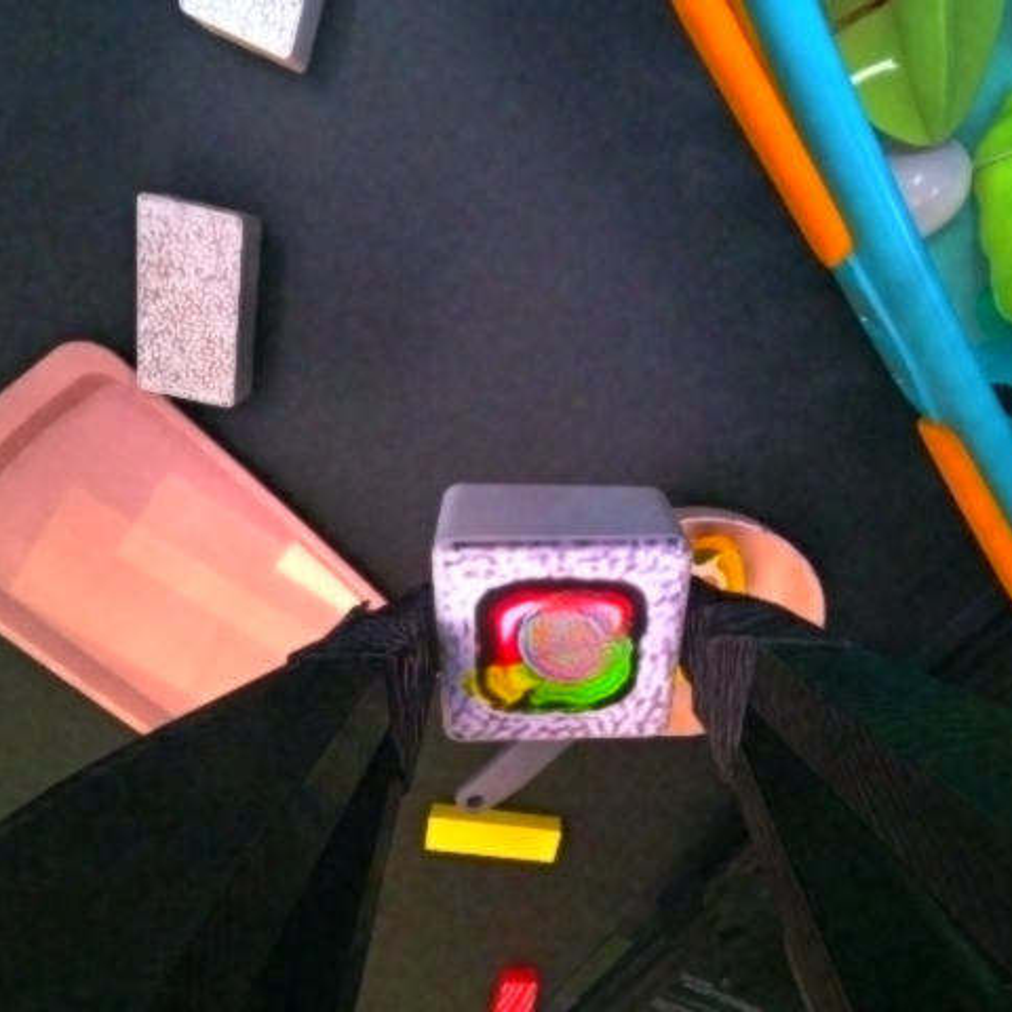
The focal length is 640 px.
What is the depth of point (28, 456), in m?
0.278
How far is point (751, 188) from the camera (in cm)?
24.2
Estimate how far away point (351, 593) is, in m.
0.309
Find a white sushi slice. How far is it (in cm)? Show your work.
Position in the image: (528, 629)
Endpoints: (562, 484), (562, 737)
Span in the image = 737 - 484 = 253 px
True span ~ 4.1 cm
Distance from the camera = focal length * true span / span in the image = 640 * 4.1 / 253 = 10.4 cm
